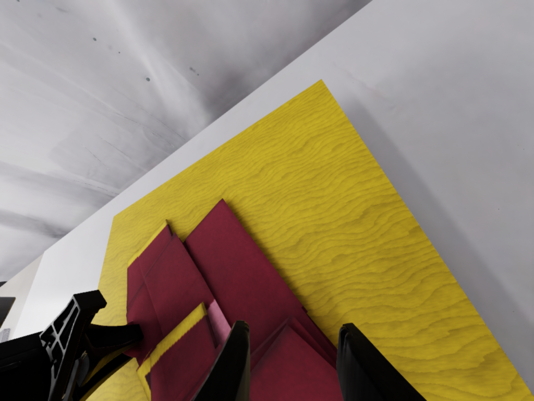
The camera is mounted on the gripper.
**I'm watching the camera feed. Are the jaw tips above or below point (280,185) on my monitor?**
below

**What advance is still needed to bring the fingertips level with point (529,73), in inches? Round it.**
7 inches

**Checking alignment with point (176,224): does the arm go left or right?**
left

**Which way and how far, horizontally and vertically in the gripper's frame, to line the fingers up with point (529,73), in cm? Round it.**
28 centimeters right, 17 centimeters up

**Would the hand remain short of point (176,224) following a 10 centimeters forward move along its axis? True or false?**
true

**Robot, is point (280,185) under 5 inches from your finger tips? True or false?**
false

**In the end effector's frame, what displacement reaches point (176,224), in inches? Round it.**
6 inches left, 1 inch down, 9 inches forward

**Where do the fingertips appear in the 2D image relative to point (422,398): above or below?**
above

